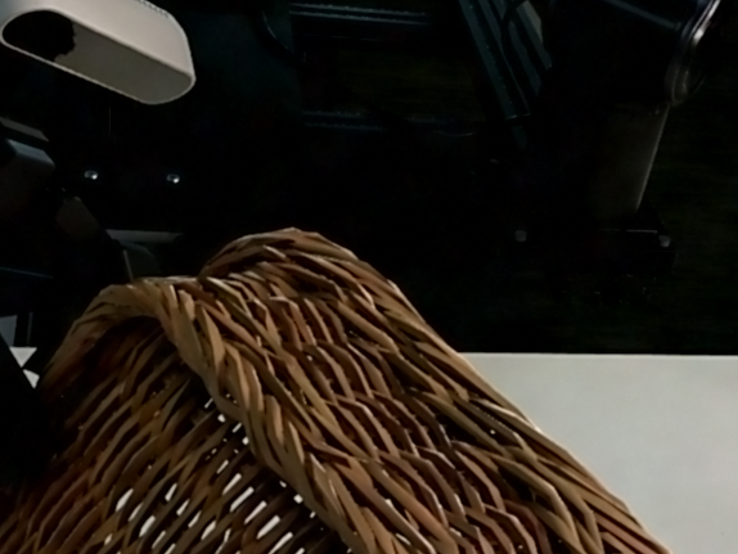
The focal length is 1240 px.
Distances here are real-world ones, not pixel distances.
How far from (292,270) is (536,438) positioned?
0.089 meters

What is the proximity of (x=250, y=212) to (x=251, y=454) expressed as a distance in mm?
568

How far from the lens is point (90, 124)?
93.1 centimetres

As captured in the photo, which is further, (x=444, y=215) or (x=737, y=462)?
(x=444, y=215)

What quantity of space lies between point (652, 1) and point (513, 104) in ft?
0.947

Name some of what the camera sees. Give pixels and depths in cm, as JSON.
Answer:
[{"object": "brown wicker basket", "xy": [193, 341], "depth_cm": 29.8}]

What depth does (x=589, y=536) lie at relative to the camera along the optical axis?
10.75 inches

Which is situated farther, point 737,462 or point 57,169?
point 57,169

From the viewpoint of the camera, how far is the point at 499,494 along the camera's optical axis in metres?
0.283

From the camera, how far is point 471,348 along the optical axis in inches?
81.09

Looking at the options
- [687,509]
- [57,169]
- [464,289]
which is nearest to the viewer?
[687,509]

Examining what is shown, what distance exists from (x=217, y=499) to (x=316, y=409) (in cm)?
3.2

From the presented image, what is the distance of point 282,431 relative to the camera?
0.276m

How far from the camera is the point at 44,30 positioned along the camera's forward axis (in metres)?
0.361

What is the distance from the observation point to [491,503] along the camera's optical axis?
11.09 inches

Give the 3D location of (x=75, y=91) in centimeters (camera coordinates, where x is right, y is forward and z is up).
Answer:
(-22.5, 97.0, 14.2)

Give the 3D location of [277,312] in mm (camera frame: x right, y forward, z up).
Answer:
(-23, 320, -9)

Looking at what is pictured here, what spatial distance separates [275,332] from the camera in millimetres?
312
